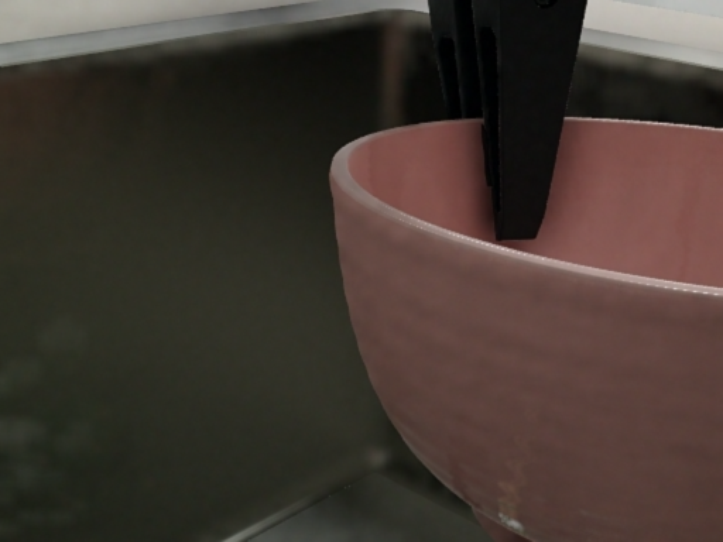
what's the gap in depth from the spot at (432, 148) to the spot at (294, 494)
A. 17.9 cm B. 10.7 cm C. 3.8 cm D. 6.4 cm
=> A.
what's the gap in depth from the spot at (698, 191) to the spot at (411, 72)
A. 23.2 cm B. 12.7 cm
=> B.
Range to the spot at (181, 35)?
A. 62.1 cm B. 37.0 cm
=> B.
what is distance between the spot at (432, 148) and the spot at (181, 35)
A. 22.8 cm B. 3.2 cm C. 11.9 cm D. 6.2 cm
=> C.
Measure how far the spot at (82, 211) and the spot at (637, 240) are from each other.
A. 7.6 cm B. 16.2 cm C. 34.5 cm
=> B.
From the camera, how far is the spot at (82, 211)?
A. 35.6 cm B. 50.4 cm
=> A.
